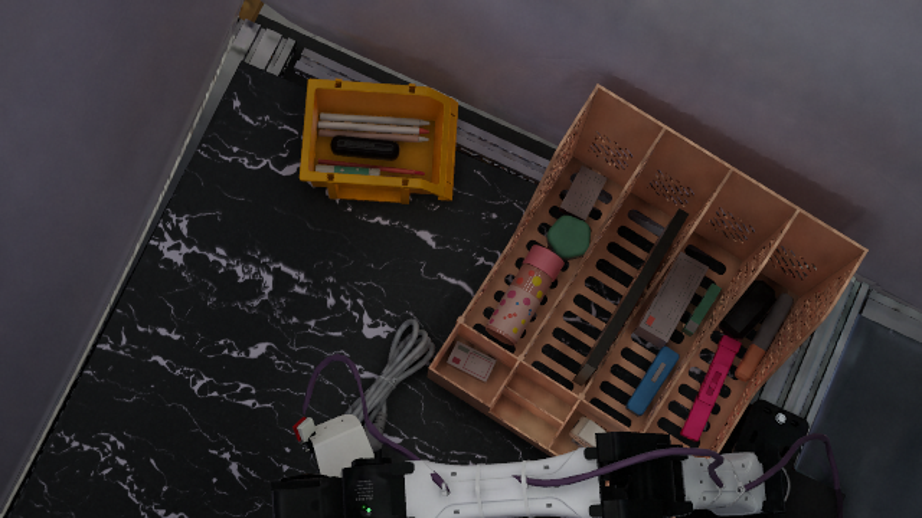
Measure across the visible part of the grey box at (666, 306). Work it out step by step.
Real span ≈ 11.1 cm
Opposite edges: (648, 340), (694, 259)
Span in the image = √((694 − 648)² + (340 − 259)²) = 93 px
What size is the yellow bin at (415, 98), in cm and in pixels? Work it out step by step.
Real span ≈ 18.4 cm
Opposite edges: (302, 136), (454, 146)
Span in the image = √((454 − 302)² + (146 − 136)²) = 152 px
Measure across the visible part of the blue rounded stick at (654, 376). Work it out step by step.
Real span ≈ 8.9 cm
Opposite edges: (631, 412), (672, 349)
Span in the image = √((672 − 631)² + (412 − 349)²) = 75 px
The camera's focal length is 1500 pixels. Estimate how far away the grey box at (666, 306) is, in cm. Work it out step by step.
Distance = focal length × real span / span in the image = 1500 × 11.1 / 93 = 179.0 cm
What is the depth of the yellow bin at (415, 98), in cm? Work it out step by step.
Distance = focal length × real span / span in the image = 1500 × 18.4 / 152 = 181.6 cm
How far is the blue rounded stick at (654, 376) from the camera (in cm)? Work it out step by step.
Distance = focal length × real span / span in the image = 1500 × 8.9 / 75 = 178.0 cm
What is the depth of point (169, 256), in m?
1.79
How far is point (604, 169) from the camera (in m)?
1.80
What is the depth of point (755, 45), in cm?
124.9
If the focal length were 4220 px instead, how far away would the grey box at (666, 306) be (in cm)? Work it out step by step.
Distance = focal length × real span / span in the image = 4220 × 11.1 / 93 = 503.7 cm
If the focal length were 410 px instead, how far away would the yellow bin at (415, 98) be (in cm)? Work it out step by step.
Distance = focal length × real span / span in the image = 410 × 18.4 / 152 = 49.6 cm
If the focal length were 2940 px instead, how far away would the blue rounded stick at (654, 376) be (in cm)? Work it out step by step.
Distance = focal length × real span / span in the image = 2940 × 8.9 / 75 = 348.9 cm
